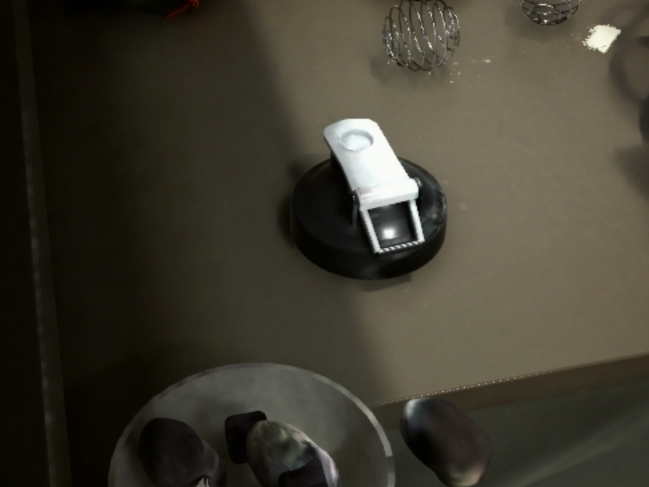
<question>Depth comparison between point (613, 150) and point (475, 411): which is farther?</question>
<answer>point (613, 150)</answer>
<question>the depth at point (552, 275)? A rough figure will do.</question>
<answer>68 cm</answer>
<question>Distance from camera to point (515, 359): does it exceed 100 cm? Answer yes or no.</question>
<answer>no</answer>
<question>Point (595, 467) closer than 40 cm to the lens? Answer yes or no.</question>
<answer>no</answer>
